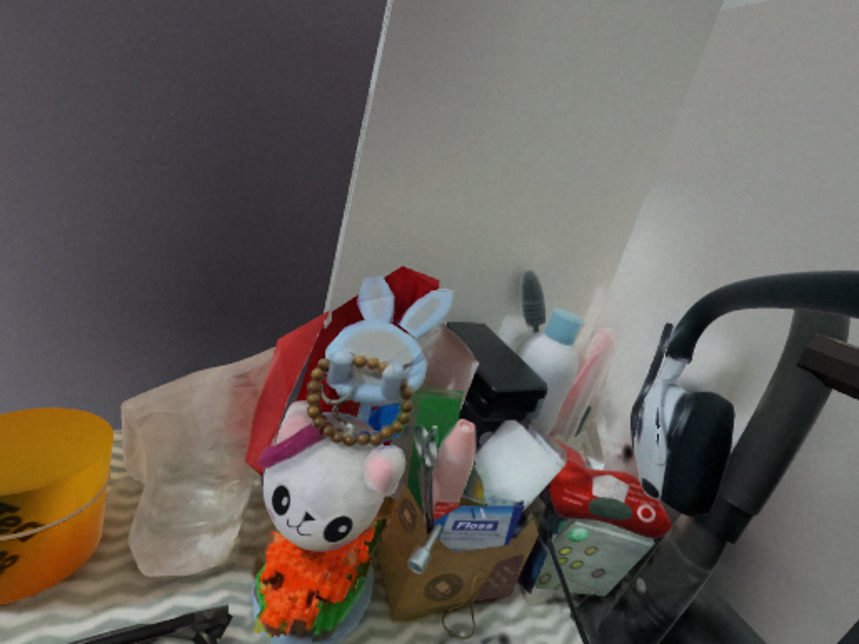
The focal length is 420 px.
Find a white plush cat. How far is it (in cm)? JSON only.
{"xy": [306, 498], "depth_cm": 27.1}
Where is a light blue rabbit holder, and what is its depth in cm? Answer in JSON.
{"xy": [376, 334], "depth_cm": 33.4}
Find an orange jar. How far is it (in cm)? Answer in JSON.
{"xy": [24, 564], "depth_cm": 30.4}
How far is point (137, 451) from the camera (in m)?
0.43
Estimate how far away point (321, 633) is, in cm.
32.5
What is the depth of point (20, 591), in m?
0.31
